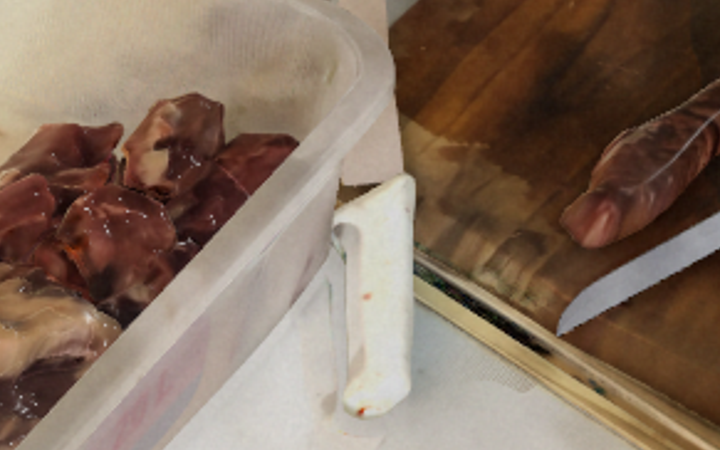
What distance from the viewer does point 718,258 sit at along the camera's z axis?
46.73 inches

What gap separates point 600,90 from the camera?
126.9 centimetres

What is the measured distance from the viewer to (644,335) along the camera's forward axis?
114.6 cm

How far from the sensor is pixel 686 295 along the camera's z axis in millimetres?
1167

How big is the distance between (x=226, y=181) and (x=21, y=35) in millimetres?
155

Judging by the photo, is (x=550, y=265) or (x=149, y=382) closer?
(x=149, y=382)

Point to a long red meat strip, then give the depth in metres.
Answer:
[612,201], 1.182 metres

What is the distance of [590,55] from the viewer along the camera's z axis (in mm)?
1289

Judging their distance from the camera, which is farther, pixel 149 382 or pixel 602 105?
pixel 602 105

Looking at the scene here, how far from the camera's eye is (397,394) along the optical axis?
1.11 m

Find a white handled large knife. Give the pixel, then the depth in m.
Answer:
(377, 384), 1.109 m

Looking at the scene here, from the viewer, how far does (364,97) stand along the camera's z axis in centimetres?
108.0

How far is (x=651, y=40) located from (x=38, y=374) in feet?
1.39

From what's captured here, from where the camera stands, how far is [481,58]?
128.2cm

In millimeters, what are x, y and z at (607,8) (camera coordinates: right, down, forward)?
(144, -126, 1318)

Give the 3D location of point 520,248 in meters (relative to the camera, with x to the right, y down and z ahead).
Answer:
(0.084, 0.012, 1.181)

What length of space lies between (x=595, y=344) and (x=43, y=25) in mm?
340

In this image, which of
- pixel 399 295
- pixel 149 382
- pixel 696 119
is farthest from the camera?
pixel 696 119

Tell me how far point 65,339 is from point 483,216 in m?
0.24
